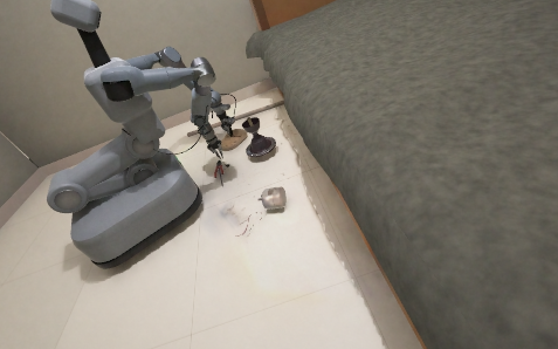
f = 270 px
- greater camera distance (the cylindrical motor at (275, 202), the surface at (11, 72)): The surface at (11, 72)
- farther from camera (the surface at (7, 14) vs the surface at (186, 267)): The surface at (7, 14)
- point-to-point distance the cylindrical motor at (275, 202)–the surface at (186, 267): 0.5 m
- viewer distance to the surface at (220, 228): 1.3 m
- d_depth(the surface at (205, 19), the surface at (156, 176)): 0.7 m
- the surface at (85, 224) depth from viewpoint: 1.2 m
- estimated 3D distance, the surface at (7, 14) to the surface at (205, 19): 1.4 m
